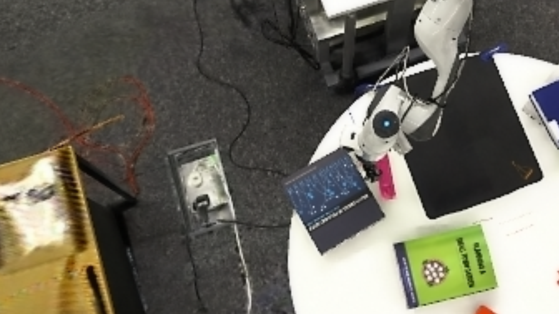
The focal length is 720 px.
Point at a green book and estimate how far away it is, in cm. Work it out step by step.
Position in the image: (460, 250)
Opposite edges: (399, 276), (490, 255)
Size in the image = √((490 − 399)² + (276 − 255)²) = 93 px
Real size ≈ 25.8 cm
Distance from the camera = focal length × real size ÷ size in the image = 720 × 25.8 ÷ 93 = 199.7 cm
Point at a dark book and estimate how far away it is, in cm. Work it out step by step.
Position in the image: (326, 205)
Opposite edges: (311, 163), (354, 237)
Size in the image = √((354 − 311)² + (237 − 163)²) = 86 px
Real size ≈ 23.9 cm
Distance from the camera = focal length × real size ÷ size in the image = 720 × 23.9 ÷ 86 = 200.1 cm
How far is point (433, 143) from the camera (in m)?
2.12
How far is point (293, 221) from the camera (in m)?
2.03
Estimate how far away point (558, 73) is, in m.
2.18
